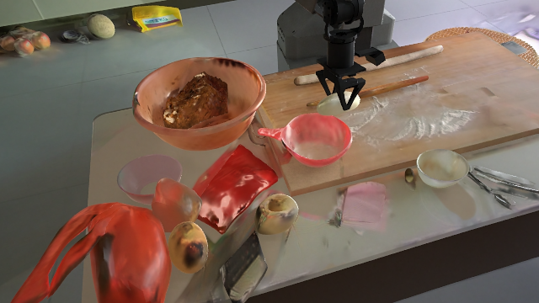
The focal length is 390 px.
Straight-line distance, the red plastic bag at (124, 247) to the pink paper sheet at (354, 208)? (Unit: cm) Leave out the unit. 47.3
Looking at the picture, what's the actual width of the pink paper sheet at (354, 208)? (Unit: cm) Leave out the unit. 10.3
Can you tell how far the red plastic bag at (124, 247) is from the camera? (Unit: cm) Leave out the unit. 69.7
